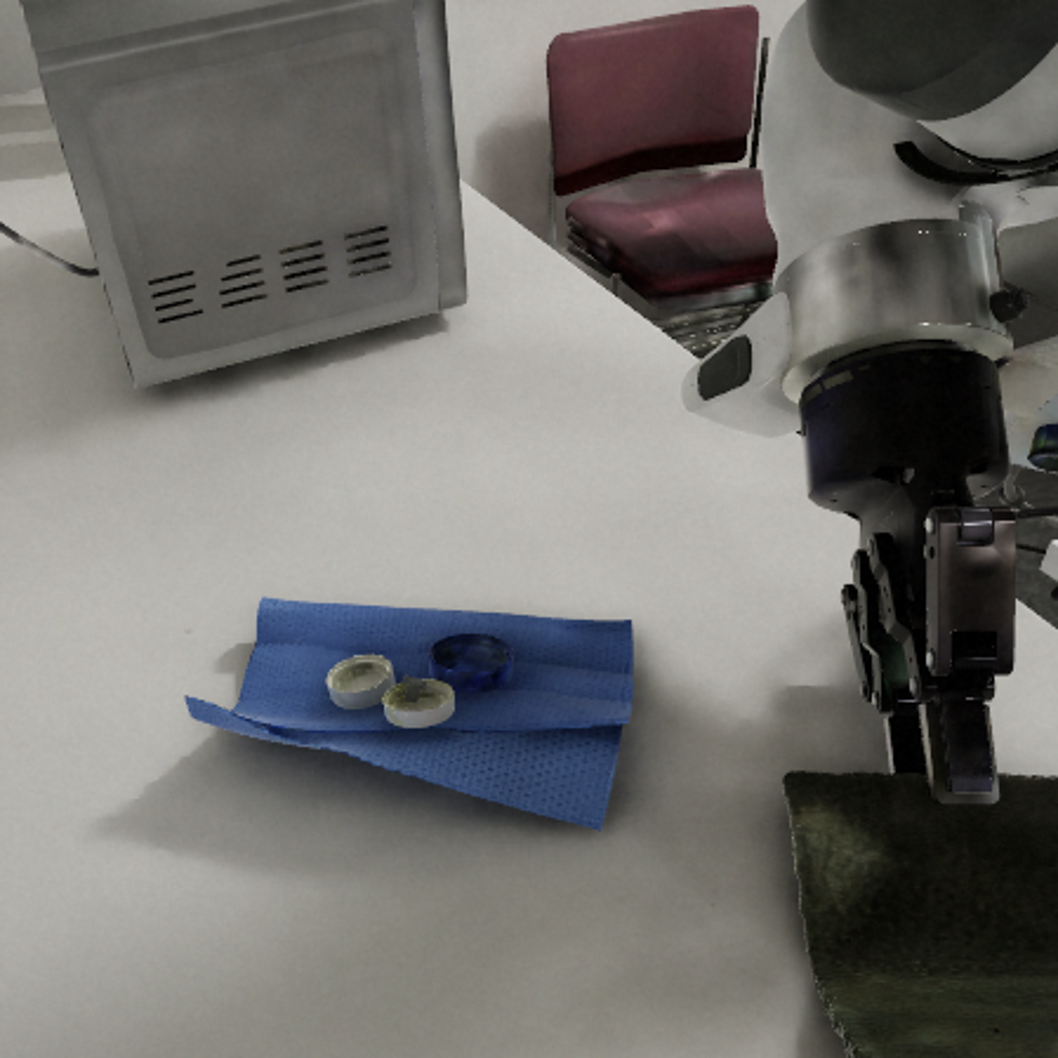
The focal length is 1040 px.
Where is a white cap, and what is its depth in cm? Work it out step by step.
Position in the image: (352, 677)
Endpoints: (330, 692), (393, 671)
Size in pixels = sqrt((393 - 330)^2 + (692 - 671)^2) = 66 px
Real size: about 3.1 cm
Distance from the camera = focal length * real size / size in pixels = 1040 * 3.1 / 66 = 48.8 cm
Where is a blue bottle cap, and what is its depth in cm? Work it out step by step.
Position in the image: (488, 672)
Endpoints: (428, 663), (511, 663)
Size in pixels = 511 - 428 = 83 px
Real size: about 3.8 cm
Distance from the camera = focal length * real size / size in pixels = 1040 * 3.8 / 83 = 47.6 cm
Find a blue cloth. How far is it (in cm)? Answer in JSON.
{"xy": [536, 764], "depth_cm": 43.9}
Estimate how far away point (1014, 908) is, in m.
0.372
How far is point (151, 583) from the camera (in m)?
0.627
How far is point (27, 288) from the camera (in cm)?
109.2
